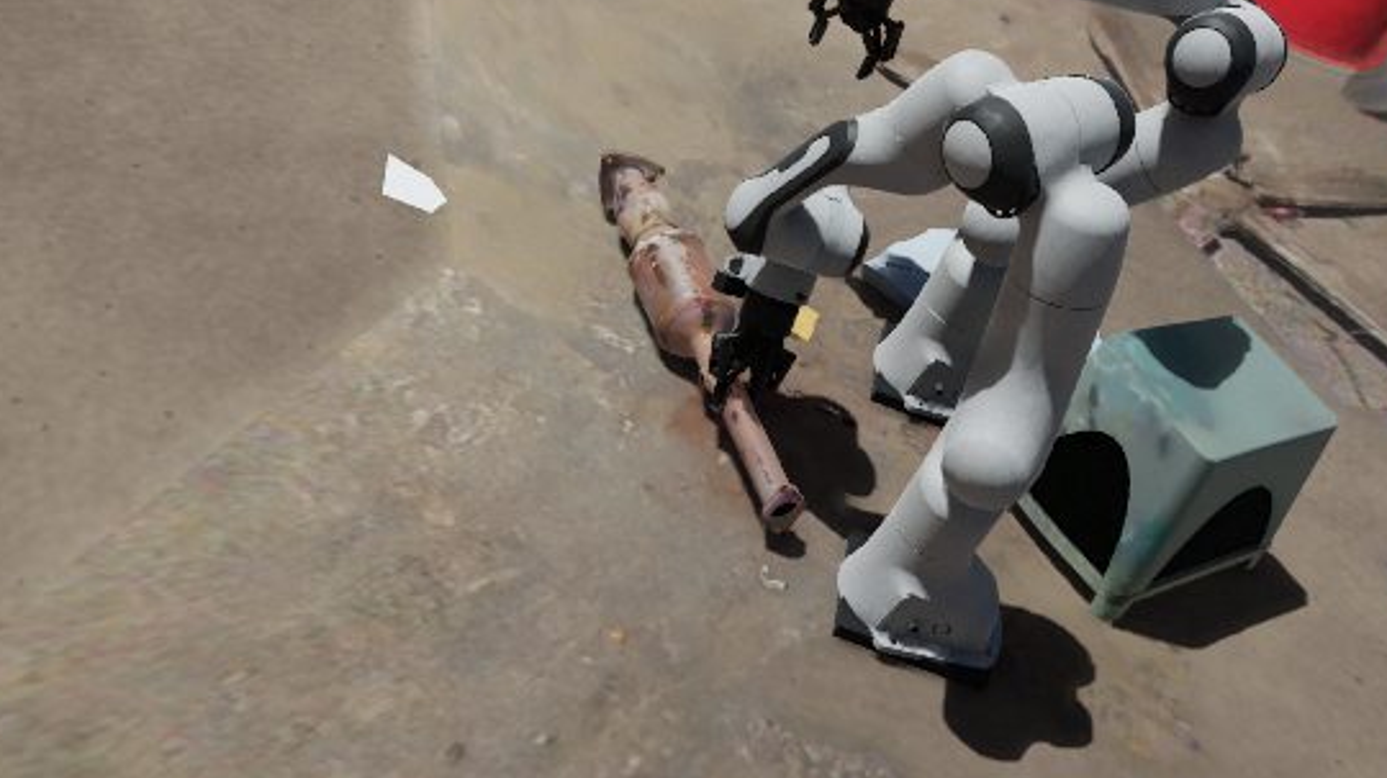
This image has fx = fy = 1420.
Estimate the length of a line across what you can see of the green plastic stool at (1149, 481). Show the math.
Real size ≈ 41.5 cm
Endpoints: (1068, 563), (1276, 356)
Size in the image = √((1276 - 1068)² + (563 - 356)²) = 293 px
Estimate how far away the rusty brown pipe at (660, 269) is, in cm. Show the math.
Real size ≈ 11.0 cm
Endpoints: (634, 283), (703, 249)
Size in the image = √((703 - 634)² + (283 - 249)²) = 77 px
Distance = focal length · real size / size in the image = 1420 · 11.0 / 77 = 202.9 cm
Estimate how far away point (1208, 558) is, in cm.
200.6
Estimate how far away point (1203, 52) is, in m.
1.646
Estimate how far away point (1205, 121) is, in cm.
172.5
